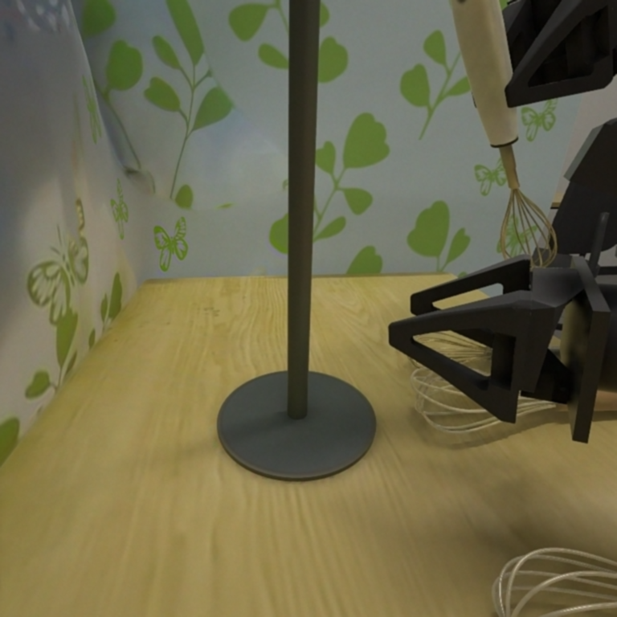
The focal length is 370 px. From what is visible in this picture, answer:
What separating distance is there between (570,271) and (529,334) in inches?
2.53

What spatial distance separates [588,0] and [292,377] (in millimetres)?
323

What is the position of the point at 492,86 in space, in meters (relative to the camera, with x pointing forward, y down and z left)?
(0.245, -0.149, -0.123)

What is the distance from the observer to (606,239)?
168.2cm

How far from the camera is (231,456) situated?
28.6 centimetres

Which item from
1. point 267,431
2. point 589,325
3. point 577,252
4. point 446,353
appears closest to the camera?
point 589,325

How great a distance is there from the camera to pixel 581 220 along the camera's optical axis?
5.160 feet

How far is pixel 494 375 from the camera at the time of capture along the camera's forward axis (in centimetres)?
19.2

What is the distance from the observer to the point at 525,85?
245 millimetres

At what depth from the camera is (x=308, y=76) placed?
0.725ft

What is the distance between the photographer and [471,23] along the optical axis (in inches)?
8.86

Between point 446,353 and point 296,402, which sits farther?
point 446,353

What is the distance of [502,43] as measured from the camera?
22.9 cm

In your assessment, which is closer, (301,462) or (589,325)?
(589,325)

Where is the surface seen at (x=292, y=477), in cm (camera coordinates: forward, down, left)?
(26.8, 12.4, 1.1)

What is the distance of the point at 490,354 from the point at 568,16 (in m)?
0.305

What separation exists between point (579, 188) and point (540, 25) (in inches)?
60.77

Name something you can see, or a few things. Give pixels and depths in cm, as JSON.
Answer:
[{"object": "dark grey utensil rack", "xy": [290, 416], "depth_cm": 32.6}, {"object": "wooden handled whisk", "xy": [435, 425], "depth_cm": 30.5}, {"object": "small steel whisk", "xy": [486, 353], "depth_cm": 42.3}]
